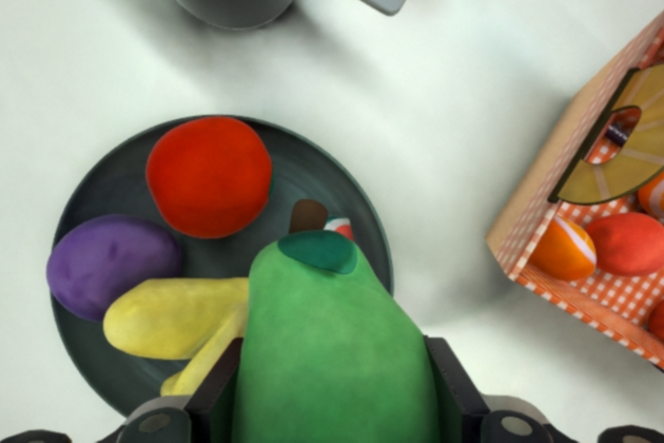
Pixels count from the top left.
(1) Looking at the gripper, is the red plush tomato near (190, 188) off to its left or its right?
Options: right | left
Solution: left
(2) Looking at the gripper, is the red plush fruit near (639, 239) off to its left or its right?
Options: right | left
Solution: right
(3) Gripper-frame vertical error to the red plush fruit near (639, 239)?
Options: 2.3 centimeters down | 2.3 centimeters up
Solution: 2.3 centimeters up
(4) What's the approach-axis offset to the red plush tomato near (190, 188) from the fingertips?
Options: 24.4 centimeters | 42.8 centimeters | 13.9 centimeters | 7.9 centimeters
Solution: 7.9 centimeters
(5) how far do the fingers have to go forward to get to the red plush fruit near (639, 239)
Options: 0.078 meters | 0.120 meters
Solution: 0.120 meters
